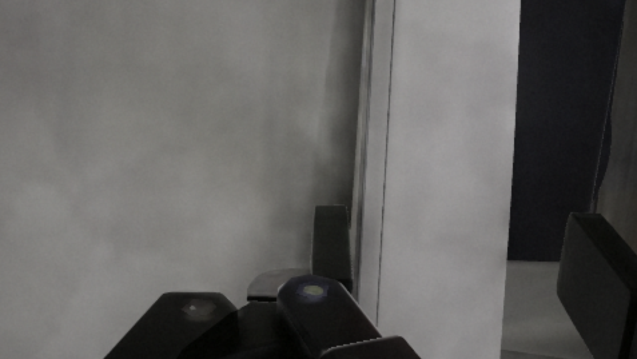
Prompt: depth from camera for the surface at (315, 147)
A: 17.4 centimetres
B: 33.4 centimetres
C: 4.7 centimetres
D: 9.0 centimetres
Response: A: 17.4 centimetres

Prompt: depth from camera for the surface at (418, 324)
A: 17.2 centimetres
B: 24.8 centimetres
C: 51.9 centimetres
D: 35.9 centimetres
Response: A: 17.2 centimetres

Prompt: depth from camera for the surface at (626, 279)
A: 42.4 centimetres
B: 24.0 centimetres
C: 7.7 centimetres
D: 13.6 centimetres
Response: D: 13.6 centimetres

